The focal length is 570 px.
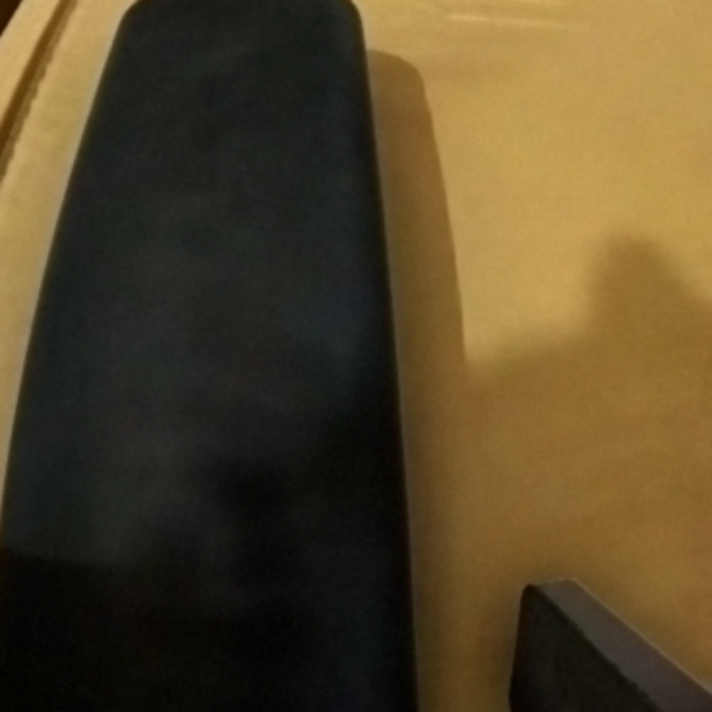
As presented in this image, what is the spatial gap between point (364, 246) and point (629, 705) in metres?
0.062

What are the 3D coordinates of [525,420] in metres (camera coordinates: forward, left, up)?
(0.101, -0.031, -0.012)

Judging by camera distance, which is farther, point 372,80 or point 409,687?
point 372,80

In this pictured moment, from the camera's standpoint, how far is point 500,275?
0.378ft

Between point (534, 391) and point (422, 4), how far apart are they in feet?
0.457

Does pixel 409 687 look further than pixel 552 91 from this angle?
No

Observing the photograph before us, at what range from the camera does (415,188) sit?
124mm

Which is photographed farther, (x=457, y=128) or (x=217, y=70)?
(x=457, y=128)

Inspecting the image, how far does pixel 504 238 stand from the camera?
4.71 inches

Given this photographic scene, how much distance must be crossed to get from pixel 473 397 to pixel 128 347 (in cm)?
6.2

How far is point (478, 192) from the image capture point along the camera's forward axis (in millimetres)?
125

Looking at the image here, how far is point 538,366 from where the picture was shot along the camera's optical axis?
10.6 cm

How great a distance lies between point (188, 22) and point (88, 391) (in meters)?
0.074

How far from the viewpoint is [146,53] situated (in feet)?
0.285

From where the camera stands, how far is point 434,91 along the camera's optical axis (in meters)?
0.142

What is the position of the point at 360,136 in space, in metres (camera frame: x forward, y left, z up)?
(0.083, -0.001, 0.034)

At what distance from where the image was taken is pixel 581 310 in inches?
4.45

